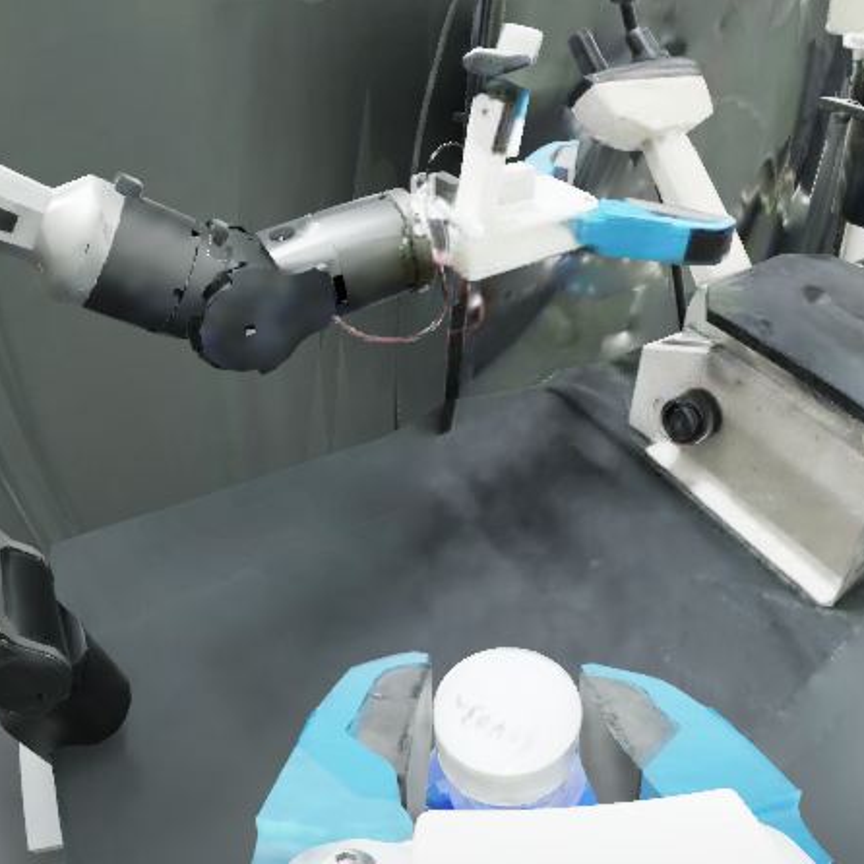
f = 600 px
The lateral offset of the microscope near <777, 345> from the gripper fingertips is 0.175 m to the right.
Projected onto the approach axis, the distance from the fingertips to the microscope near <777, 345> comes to 0.197 m.
